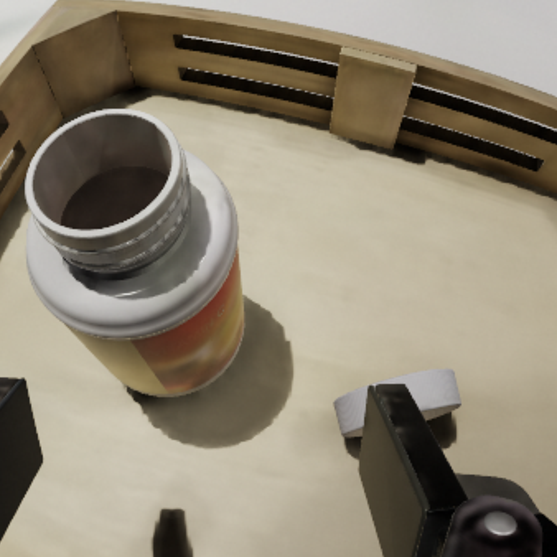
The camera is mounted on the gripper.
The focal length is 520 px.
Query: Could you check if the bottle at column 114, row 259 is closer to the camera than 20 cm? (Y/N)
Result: Y
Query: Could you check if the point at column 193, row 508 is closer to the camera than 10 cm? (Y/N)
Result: N
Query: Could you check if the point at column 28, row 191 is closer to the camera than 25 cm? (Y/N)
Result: Y
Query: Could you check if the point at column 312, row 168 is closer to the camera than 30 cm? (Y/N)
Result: Y
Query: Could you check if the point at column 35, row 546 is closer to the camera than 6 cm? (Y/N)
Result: N
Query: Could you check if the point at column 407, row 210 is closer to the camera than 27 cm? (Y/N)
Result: Y
